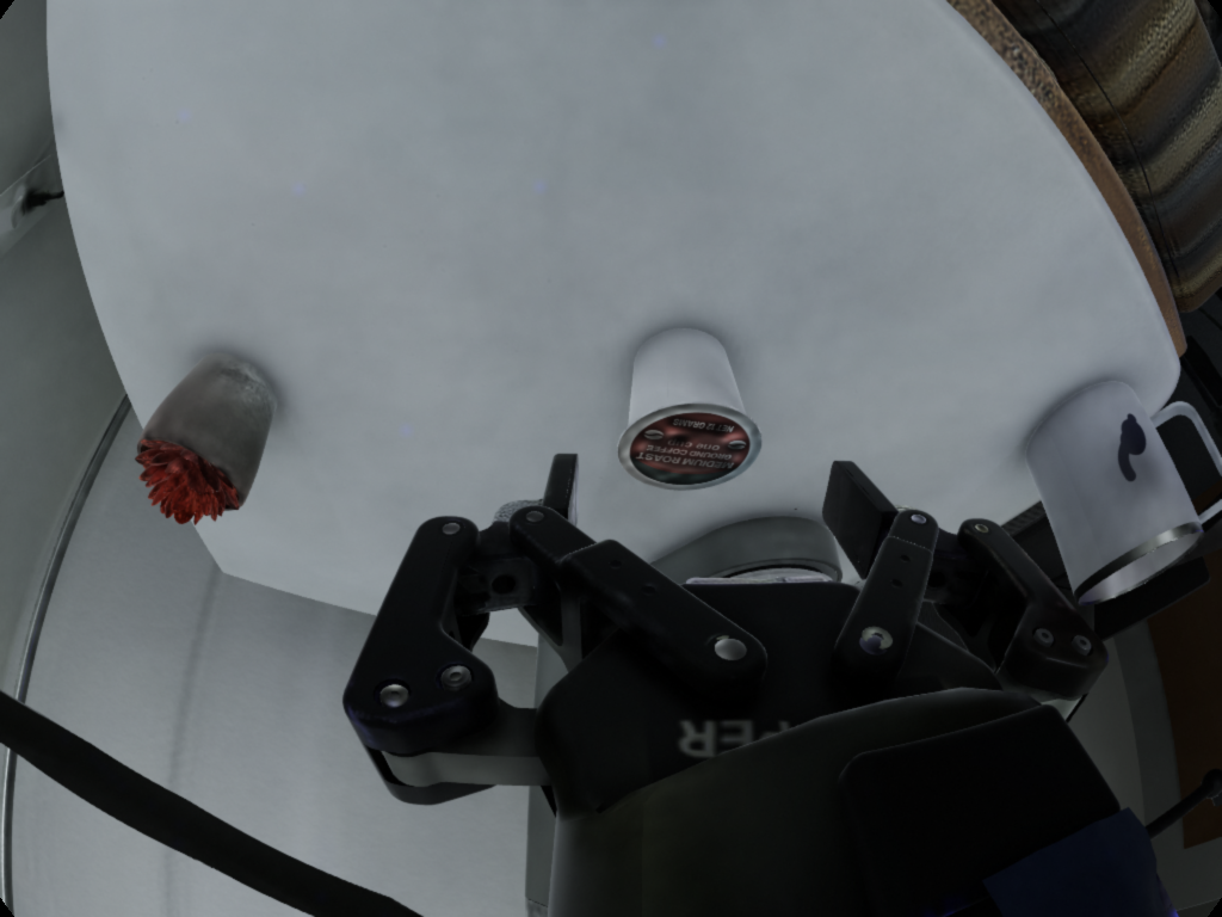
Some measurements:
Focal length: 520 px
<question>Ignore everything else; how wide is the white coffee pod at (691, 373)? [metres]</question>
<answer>0.045</answer>
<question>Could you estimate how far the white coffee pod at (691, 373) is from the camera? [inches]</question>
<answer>6.7</answer>
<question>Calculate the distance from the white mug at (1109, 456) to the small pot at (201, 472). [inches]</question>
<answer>16.8</answer>
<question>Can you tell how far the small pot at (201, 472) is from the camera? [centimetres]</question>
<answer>17.2</answer>
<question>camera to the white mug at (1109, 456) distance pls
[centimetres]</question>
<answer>17.6</answer>
